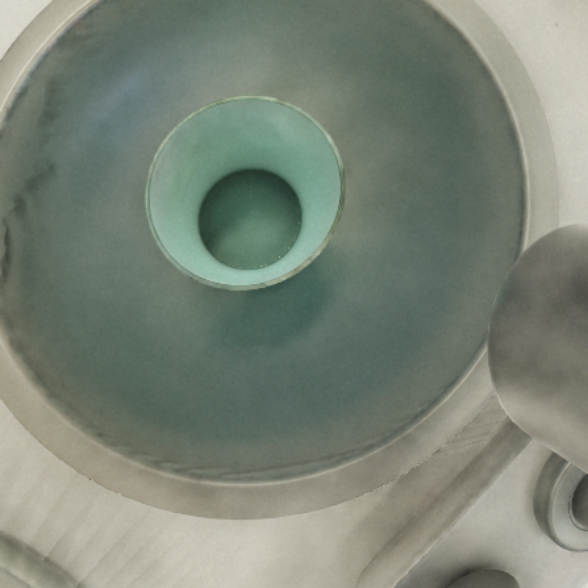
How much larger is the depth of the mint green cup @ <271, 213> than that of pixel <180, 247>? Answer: 4.7 cm.
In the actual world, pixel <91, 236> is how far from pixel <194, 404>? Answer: That's roughly 6.6 cm.
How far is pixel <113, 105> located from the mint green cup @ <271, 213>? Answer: approx 6.8 cm
